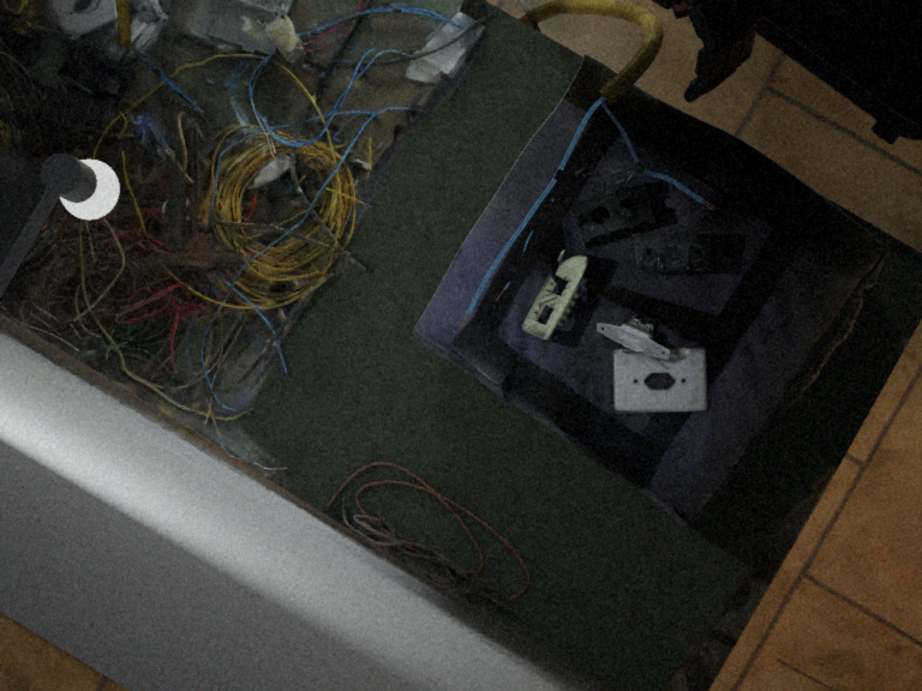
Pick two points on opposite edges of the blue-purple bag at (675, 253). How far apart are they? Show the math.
Actual size ≈ 44.9 cm
Endpoints: (554, 431), (749, 145)
Size in the image = √((749 - 554)² + (431 - 145)²) = 346 px
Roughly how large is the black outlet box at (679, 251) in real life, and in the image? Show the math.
Actual size ≈ 9.3 cm
Endpoints: (635, 253), (709, 251)
Size in the image = √((709 - 635)² + (253 - 251)²) = 74 px
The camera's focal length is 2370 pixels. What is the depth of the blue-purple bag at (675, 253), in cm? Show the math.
Distance from the camera = focal length · actual size / size in the image = 2370 · 44.9 / 346 = 307.6 cm
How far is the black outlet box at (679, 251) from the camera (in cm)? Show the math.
Distance from the camera = focal length · actual size / size in the image = 2370 · 9.3 / 74 = 297.9 cm
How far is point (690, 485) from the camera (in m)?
3.039
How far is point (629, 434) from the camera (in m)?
3.038
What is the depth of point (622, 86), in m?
3.047
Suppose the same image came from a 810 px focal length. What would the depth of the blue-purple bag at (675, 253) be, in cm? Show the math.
Distance from the camera = focal length · actual size / size in the image = 810 · 44.9 / 346 = 105.1 cm
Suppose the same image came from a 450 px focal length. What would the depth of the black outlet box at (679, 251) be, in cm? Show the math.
Distance from the camera = focal length · actual size / size in the image = 450 · 9.3 / 74 = 56.6 cm
